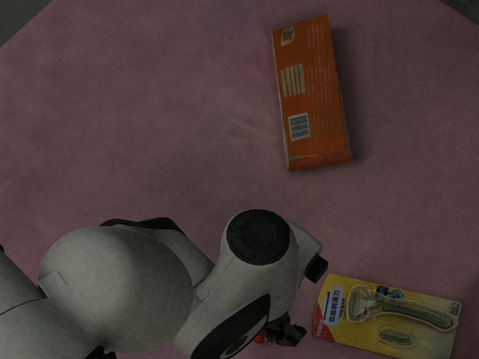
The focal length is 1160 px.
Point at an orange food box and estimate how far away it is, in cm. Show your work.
Pixel: (322, 133)
Edges: (296, 23), (320, 167)
Size in pixels = √((320 − 296)² + (167 − 23)²) = 146 px
Physical size ≈ 21.7 cm
Distance from the camera = focal length × physical size / size in pixels = 1160 × 21.7 / 146 = 172.4 cm
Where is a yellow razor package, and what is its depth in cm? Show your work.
Pixel: (426, 323)
Edges: (315, 305), (455, 336)
Size in pixels = √((455 − 315)² + (336 − 305)²) = 143 px
Physical size ≈ 19.3 cm
Distance from the camera = focal length × physical size / size in pixels = 1160 × 19.3 / 143 = 156.6 cm
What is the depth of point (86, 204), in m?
1.678
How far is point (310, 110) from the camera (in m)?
1.643
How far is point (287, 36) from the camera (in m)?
1.687
